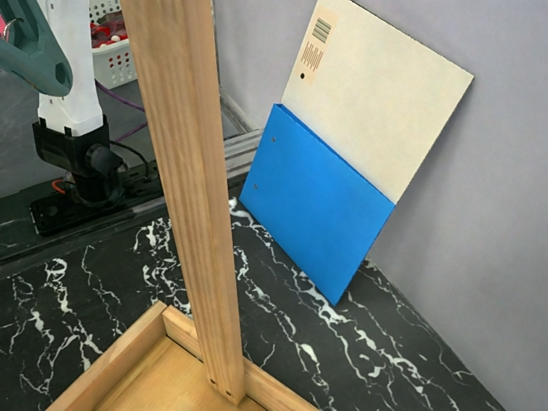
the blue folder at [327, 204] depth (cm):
56
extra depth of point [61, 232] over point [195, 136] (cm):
42
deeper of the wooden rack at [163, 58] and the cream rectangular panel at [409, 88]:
cream rectangular panel
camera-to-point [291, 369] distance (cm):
52
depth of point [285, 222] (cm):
63
